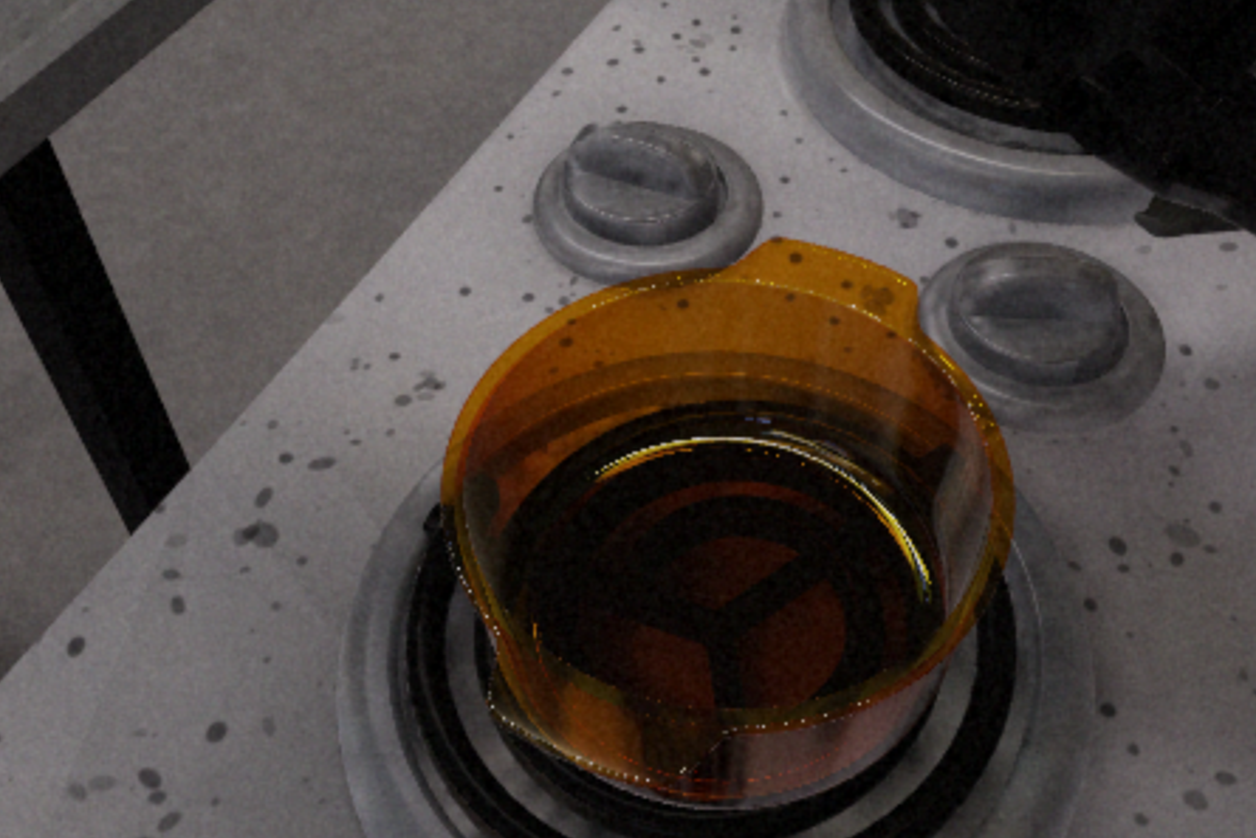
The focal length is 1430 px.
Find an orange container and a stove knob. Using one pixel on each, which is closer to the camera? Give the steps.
Orange container: at (695, 579), depth ≈ 24.6 cm
Stove knob: at (1042, 325), depth ≈ 30.0 cm
Compare the depths: 24.6 < 30.0
Closer: orange container
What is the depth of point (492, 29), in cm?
139.0
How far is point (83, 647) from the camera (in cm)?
26.0
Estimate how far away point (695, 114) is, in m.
0.362
